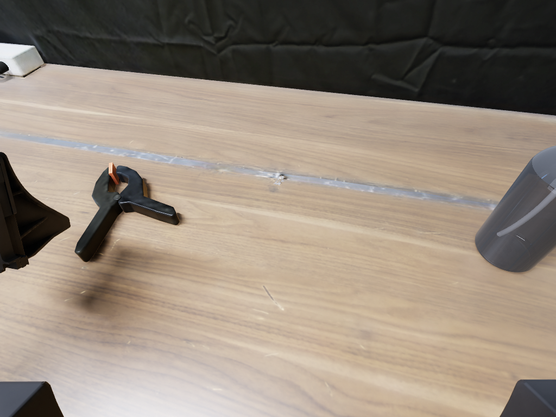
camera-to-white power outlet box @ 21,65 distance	731 mm
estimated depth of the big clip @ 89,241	396 mm
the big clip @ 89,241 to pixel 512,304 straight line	501 mm
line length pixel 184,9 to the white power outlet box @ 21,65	440 mm
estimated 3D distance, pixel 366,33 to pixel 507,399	567 mm
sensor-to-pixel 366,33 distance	567 mm
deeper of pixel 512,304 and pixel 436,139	pixel 436,139
